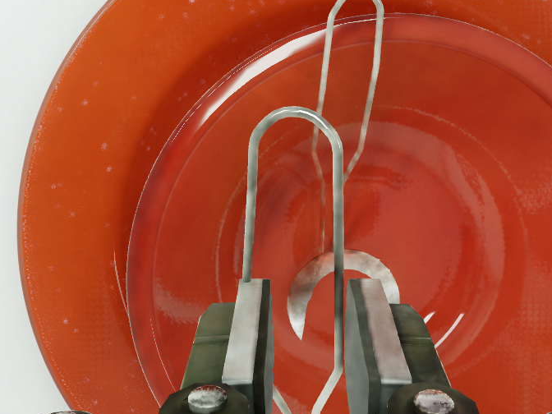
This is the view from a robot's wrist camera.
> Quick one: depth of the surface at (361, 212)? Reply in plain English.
Relative to the camera, the surface at (361, 212) sits at a depth of 9.7 in.
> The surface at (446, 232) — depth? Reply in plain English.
From the lens, the surface at (446, 232) is about 9.8 in away.
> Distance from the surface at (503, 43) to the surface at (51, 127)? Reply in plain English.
The distance from the surface at (51, 127) to the surface at (503, 43) is 6.2 in.
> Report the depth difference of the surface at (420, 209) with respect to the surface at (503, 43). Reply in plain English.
The surface at (420, 209) is more remote from the camera than the surface at (503, 43) by 2.5 in.
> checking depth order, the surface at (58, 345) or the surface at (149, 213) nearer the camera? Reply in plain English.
In this photo, of the surface at (58, 345) and the surface at (149, 213), the one closer to the camera is the surface at (149, 213).
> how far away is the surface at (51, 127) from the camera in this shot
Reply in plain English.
The distance from the camera to the surface at (51, 127) comes out to 8.8 in.
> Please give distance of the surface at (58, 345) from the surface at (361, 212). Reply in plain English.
Taking depth into account, the surface at (58, 345) and the surface at (361, 212) are 5.1 in apart.
